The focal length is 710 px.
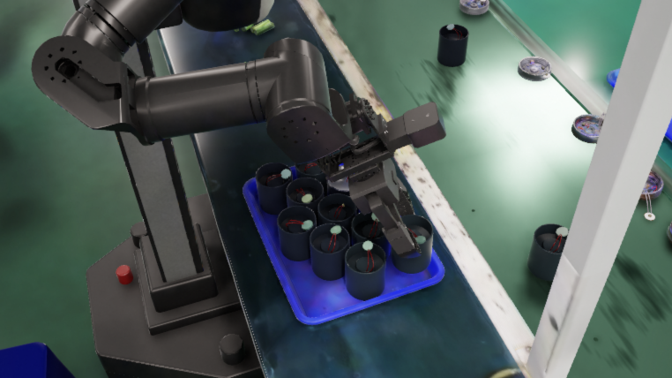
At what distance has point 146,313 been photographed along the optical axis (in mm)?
1644

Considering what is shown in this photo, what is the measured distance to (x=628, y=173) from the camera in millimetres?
695

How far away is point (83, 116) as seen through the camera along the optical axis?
0.79 meters

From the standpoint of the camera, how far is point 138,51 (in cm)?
119.2

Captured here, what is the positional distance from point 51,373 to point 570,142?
1101mm

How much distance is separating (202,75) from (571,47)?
3.356 ft

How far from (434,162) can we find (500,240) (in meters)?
0.22

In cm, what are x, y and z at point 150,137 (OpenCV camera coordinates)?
(-22.1, -6.2, 84.7)

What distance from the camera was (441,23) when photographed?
65.55 inches

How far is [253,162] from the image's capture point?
1338 millimetres

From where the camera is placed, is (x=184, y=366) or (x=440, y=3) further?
(x=440, y=3)

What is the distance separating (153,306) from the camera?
1.66 m

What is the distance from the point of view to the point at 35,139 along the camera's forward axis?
2568 millimetres

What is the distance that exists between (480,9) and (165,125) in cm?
105.5

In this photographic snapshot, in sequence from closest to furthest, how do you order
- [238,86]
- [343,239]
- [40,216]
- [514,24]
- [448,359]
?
[238,86], [448,359], [343,239], [514,24], [40,216]

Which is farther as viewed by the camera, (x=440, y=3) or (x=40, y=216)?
(x=40, y=216)

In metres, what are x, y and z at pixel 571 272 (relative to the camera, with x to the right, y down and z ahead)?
(0.274, 0.097, 0.825)
